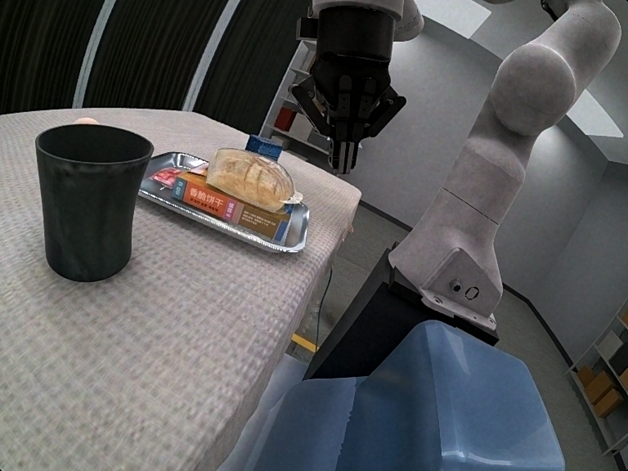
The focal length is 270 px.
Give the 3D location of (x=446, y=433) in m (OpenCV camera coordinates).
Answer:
(0.095, 0.143, 0.141)

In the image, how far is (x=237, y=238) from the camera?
0.29m

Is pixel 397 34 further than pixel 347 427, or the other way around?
pixel 397 34

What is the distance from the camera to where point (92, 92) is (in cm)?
68.5

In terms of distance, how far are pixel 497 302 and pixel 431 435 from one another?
0.928 feet

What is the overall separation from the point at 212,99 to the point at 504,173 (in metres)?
1.33

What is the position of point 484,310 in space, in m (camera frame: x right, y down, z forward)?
(0.265, 0.116, 0.351)

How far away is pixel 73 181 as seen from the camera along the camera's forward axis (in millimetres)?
106

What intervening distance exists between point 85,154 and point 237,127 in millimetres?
1398

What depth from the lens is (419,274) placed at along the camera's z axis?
0.36 m

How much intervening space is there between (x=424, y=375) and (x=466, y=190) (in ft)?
0.80

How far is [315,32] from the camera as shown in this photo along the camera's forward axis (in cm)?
24.4

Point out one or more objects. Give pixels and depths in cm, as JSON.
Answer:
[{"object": "black container", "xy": [76, 232], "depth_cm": 12.6}]

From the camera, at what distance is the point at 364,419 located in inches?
9.86

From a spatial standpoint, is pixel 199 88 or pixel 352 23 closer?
pixel 352 23

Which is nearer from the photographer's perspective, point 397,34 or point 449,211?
point 449,211

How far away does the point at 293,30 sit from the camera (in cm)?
123.1

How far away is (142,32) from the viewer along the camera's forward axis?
69.1cm
